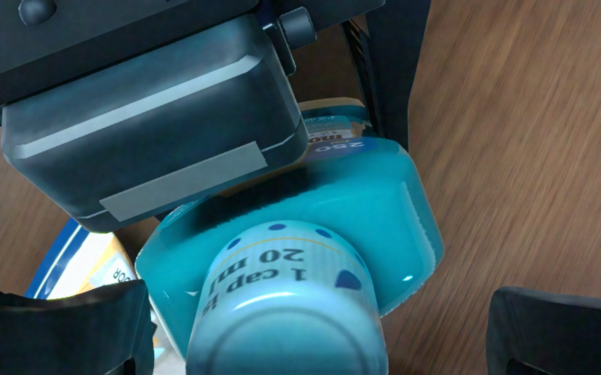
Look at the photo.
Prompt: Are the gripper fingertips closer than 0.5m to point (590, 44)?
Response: yes

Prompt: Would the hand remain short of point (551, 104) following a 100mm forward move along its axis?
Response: yes

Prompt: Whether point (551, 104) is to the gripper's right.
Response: yes

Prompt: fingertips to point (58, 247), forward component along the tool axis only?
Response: Only counting the approach direction, point (58, 247) is forward of the fingertip plane by 11.9cm.

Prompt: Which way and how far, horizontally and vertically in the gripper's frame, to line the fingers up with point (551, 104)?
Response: Aligning the claw with point (551, 104) in the gripper's own frame takes 13.0cm right and 1.2cm up.

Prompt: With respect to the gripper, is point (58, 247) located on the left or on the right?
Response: To center on point (58, 247), the arm must translate left.

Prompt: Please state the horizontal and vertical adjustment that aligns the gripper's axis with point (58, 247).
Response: The sideways and vertical offset from the gripper's axis to point (58, 247) is 9.7cm left and 3.0cm down.

